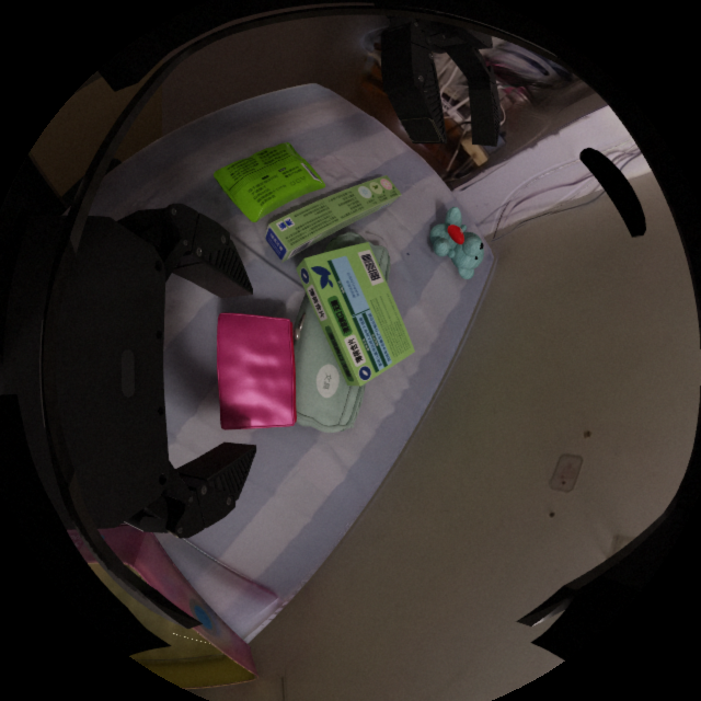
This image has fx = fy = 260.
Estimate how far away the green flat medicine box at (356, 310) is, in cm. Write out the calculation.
Physical size ~ 12.2 cm
Endpoints: (330, 250), (383, 371)
Apparent size = sqrt((383 - 330)**2 + (371 - 250)**2) = 132 px
Distance from the camera = focal length * physical size / apparent size = 260 * 12.2 / 132 = 24.0 cm
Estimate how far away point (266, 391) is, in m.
0.206
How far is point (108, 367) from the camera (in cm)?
4.6
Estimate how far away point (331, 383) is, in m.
0.242
